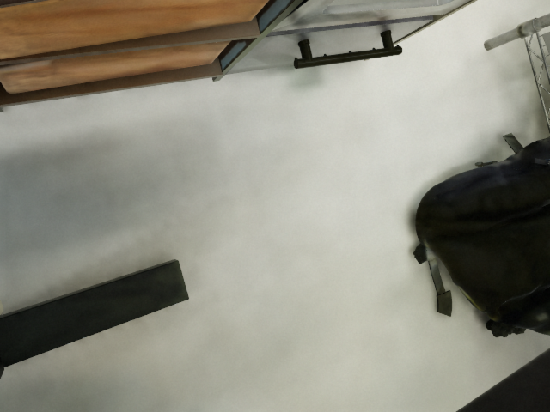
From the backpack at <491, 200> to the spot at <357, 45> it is 407 millimeters.
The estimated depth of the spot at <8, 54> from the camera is 423 millimeters.
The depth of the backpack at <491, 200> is 852 millimeters.
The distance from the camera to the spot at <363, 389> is 864 millimeters.
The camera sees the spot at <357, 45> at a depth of 752 millimeters.
